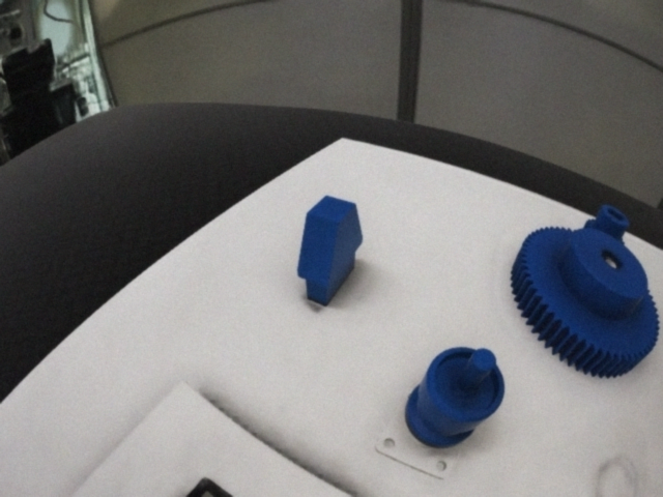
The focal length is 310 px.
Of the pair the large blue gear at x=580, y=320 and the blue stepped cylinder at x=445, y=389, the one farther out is the large blue gear.
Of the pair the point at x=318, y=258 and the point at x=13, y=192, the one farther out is the point at x=13, y=192.
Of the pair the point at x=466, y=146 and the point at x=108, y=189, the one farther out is the point at x=466, y=146.
